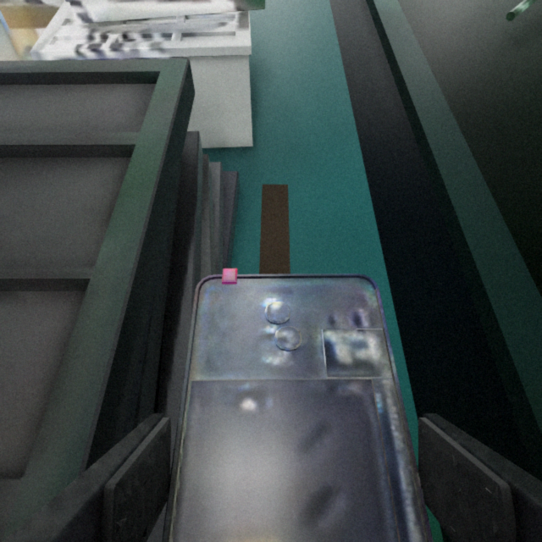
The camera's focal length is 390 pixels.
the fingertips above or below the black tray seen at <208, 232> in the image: below
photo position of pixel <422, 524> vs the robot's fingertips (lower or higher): lower
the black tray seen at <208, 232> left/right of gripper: left
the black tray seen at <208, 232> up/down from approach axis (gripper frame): up by 11 cm
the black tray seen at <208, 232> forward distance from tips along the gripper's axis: 28 cm
